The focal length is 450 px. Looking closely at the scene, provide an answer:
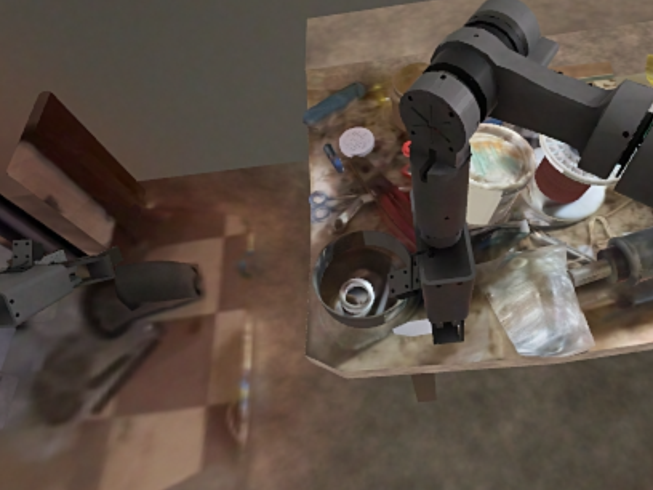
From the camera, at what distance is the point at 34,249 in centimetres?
63.5

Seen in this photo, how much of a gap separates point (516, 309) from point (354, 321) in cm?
19.8

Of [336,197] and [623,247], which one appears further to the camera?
[336,197]

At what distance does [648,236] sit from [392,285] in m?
0.319

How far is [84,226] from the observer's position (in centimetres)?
160.3

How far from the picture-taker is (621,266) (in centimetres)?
48.6

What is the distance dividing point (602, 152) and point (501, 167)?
0.344m

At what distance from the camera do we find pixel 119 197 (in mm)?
1779

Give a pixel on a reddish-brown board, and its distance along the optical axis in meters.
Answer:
(58, 138), 1.537 meters

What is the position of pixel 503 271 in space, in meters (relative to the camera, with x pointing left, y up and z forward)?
(-0.237, -0.035, 0.563)

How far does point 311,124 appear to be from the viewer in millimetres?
773

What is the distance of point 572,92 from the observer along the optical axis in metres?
0.230

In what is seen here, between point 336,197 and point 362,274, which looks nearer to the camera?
point 362,274

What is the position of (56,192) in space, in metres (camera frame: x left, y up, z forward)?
(0.794, 0.149, 1.496)

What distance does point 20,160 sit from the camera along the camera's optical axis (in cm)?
139.8

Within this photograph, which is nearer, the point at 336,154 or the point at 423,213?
the point at 423,213

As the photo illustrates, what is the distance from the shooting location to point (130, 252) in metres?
1.795

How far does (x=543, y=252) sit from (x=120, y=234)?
157.2 cm
